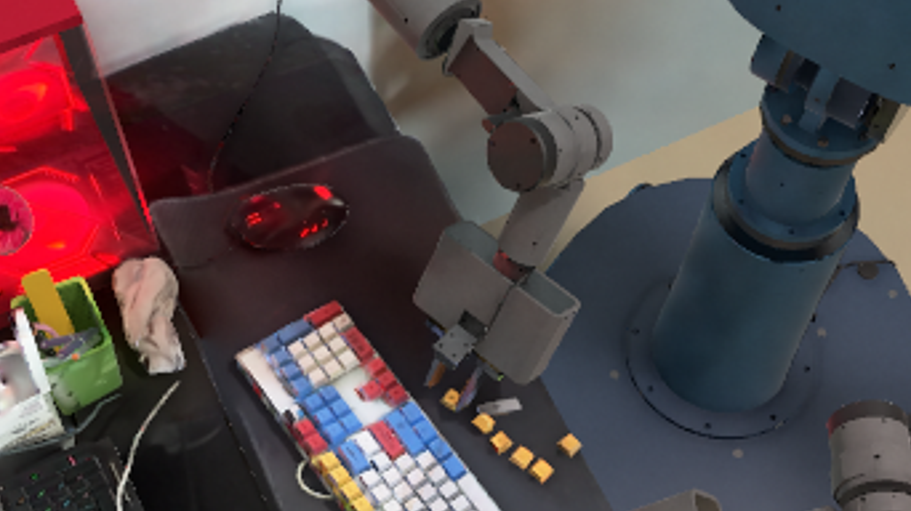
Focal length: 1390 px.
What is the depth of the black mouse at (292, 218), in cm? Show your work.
Physical size ≈ 12.1 cm
Opposite edges: (234, 230), (348, 207)
Apparent size = √((348 − 234)² + (230 − 207)²) = 116 px
Depth = focal length × physical size / apparent size = 1390 × 12.1 / 116 = 145.0 cm
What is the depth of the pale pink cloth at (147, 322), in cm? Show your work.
Physical size ≈ 11.7 cm
Opposite edges: (143, 260), (151, 372)
Apparent size = √((151 − 143)² + (372 − 260)²) = 112 px
Depth = focal length × physical size / apparent size = 1390 × 11.7 / 112 = 145.2 cm
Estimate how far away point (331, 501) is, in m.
1.32
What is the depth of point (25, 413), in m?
1.28
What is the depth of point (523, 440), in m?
1.35
